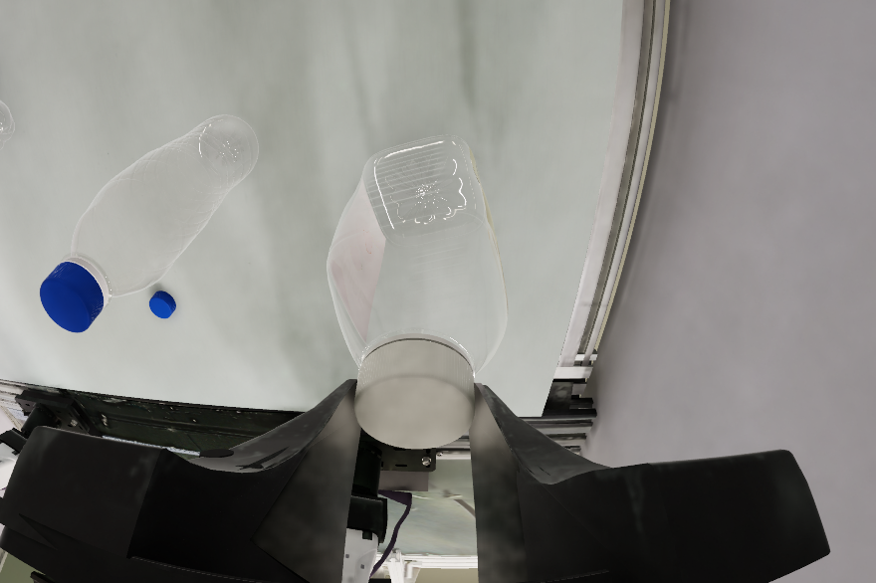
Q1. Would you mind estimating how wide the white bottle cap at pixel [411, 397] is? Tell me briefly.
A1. Roughly 0.039 m.

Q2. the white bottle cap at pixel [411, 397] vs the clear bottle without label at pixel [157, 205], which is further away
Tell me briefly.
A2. Looks like the clear bottle without label.

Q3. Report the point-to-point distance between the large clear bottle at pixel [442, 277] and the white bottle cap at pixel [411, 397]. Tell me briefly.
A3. Close to 0.046 m.

